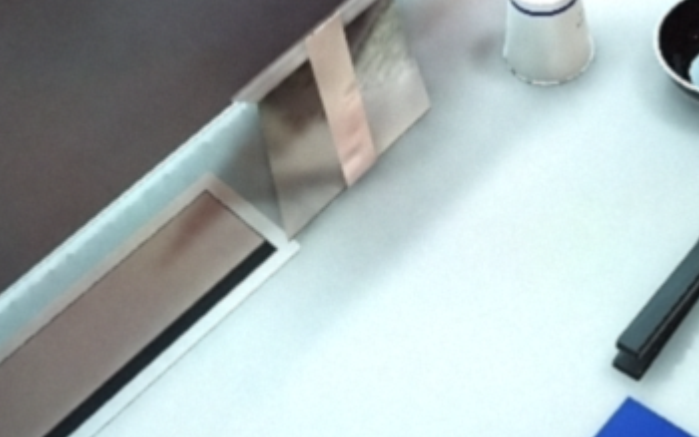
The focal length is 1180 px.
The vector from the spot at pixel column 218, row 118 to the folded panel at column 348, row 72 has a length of 19.5 centimetres.
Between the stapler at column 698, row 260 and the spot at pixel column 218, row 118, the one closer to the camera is the stapler at column 698, row 260.
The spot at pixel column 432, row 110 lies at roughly 99.0 centimetres from the camera.
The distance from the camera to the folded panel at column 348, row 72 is 86.9 centimetres.
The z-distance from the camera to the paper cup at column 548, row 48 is 95.0 centimetres.
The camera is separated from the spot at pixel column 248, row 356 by 89.2 centimetres.
